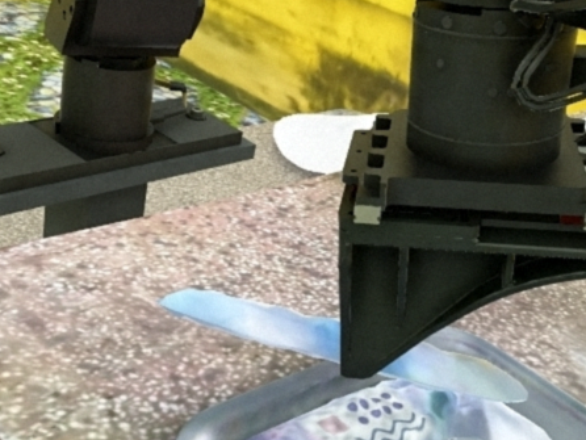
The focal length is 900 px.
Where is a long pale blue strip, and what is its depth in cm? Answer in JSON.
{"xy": [323, 344], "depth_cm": 38.0}
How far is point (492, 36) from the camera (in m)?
0.291
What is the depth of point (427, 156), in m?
0.322
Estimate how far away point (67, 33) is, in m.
0.563
